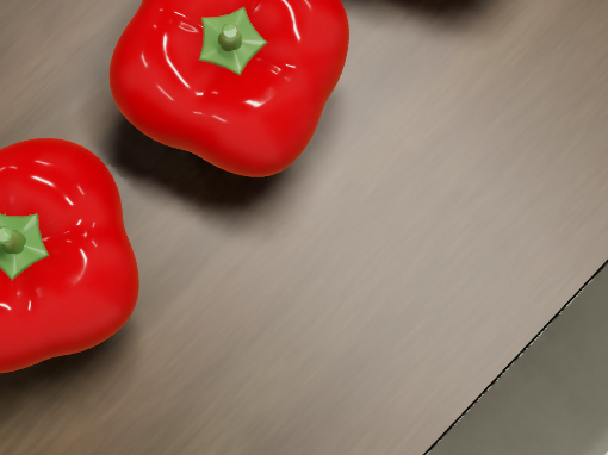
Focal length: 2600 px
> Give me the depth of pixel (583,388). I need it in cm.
169.2 cm
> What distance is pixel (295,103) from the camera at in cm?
87.9 cm
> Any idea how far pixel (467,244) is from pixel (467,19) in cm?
8.6 cm
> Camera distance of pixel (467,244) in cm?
95.9 cm
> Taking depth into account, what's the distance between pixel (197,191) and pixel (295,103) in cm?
9.5 cm
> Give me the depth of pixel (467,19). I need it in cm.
97.3 cm
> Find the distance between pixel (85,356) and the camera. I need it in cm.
95.2 cm
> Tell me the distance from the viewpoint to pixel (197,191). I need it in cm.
96.2 cm
